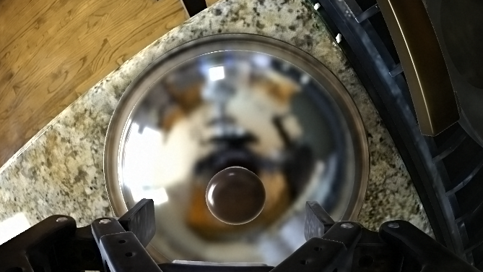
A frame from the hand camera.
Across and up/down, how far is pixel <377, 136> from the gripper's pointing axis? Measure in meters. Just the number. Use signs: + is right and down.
0.144, -0.033
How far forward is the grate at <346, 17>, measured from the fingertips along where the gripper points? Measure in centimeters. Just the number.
7.6
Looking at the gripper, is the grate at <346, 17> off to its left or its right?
right
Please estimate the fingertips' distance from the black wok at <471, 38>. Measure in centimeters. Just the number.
29.4
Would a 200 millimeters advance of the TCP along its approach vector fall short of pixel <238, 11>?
no
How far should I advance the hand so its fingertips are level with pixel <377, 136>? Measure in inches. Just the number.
4.0
